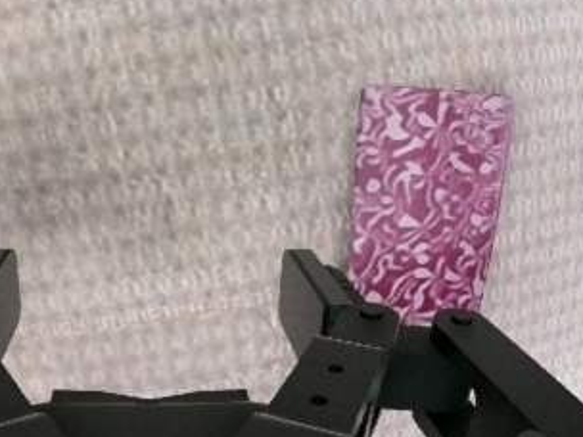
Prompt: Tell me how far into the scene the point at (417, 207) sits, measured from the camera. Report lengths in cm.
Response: 19.4

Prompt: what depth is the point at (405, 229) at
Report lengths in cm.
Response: 19.5

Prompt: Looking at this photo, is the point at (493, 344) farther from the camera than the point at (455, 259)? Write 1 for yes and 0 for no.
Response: 0

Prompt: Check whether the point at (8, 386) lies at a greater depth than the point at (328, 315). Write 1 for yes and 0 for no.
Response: 0

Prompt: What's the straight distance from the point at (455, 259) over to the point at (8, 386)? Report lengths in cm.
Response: 16.7

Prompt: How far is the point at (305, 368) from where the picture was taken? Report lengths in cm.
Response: 8.4

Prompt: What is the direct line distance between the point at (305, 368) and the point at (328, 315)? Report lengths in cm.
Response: 3.6

